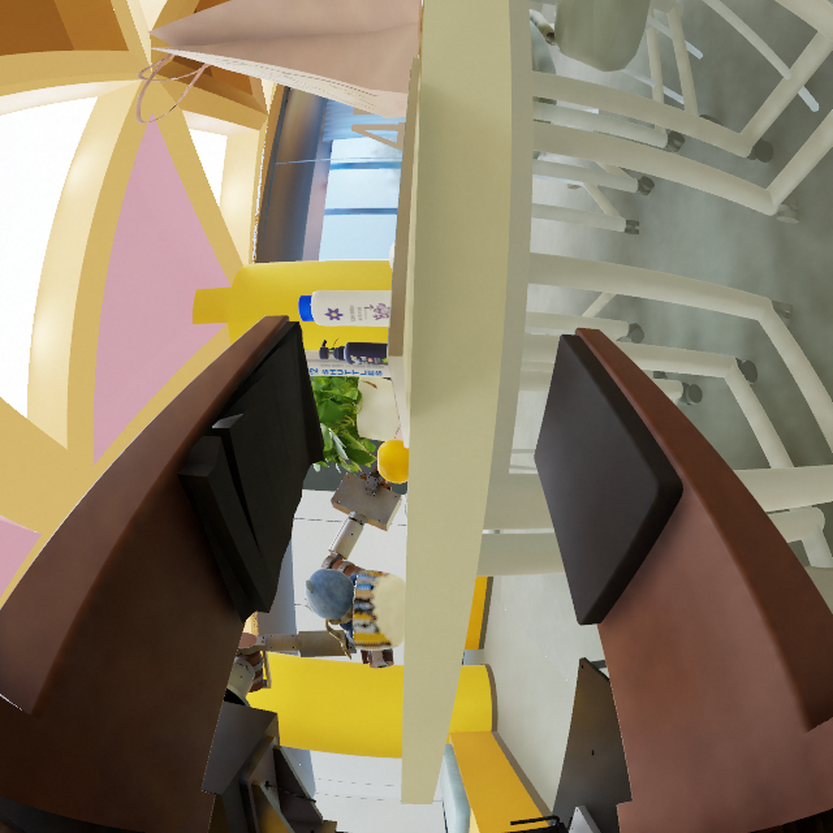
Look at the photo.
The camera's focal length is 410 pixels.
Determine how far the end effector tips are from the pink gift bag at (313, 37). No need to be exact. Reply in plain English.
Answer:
Around 31 cm to the pink gift bag at (313, 37).
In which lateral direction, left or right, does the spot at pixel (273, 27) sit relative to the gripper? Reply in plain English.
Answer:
I'd say left.
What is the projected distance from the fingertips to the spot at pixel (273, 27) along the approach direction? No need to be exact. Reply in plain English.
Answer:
Around 26 cm forward.
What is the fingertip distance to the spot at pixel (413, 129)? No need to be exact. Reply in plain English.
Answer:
It measures 6 cm.
